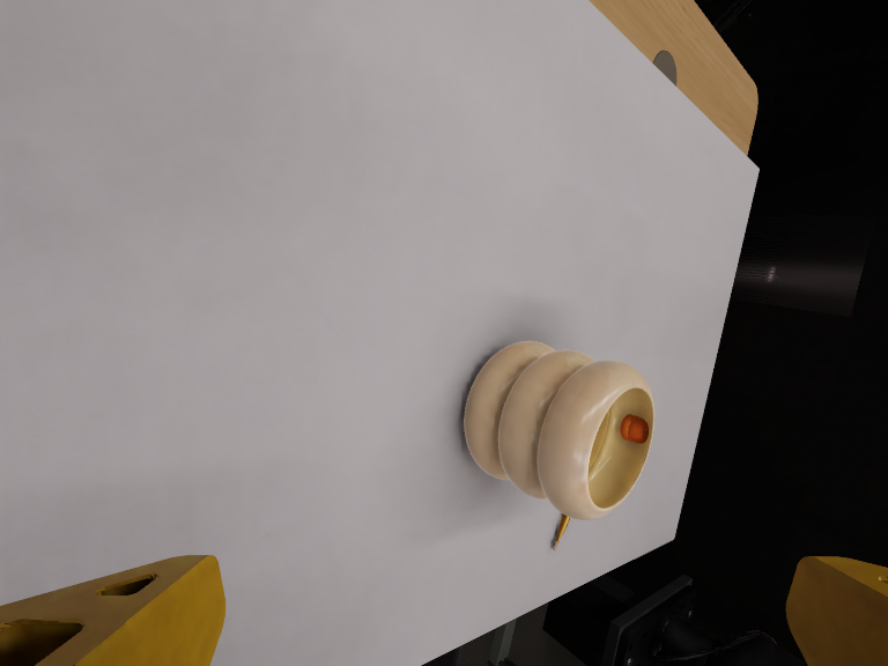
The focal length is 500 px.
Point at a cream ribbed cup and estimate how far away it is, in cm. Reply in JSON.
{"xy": [572, 453], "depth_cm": 28.4}
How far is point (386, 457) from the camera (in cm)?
31.4
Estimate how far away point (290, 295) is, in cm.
25.2
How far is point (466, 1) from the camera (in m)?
0.29
